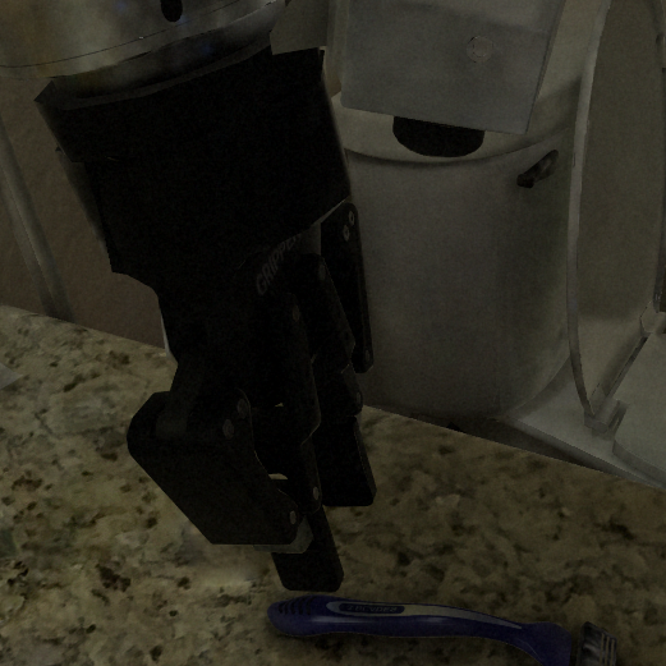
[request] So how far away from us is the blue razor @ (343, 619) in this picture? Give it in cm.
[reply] 34.8
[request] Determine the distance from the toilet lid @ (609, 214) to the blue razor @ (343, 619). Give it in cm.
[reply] 82.9
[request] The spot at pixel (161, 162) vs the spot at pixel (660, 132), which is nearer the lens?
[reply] spot at pixel (161, 162)
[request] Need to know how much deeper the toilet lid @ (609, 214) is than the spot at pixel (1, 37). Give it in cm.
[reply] 86.1
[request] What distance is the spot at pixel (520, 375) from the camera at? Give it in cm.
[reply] 111.2
